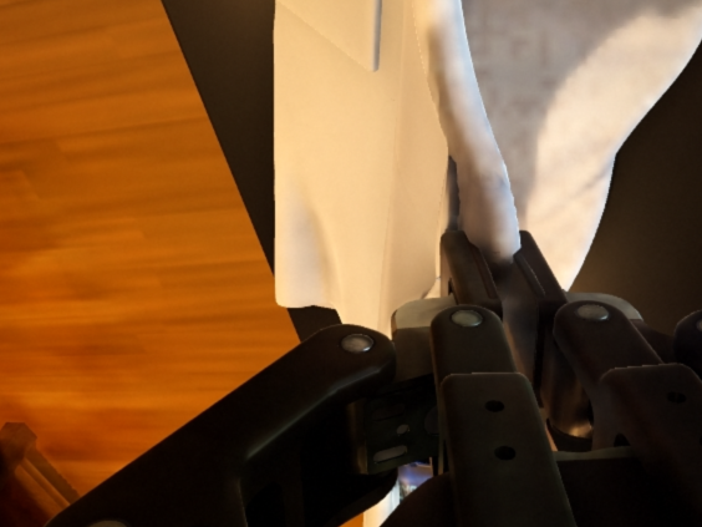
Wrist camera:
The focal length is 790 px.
**Question:** The spot at (532, 282) nearer to the lens than the spot at (217, 202)? True or false?
**Answer:** true

**Question:** How much distance lies between the spot at (217, 202) and the spot at (532, 282), point to point? (Unit: cm)
**Answer:** 126.1

**Question:** Next, the distance between the spot at (120, 77) and the spot at (39, 189). (Unit: cm)
**Answer:** 32.4

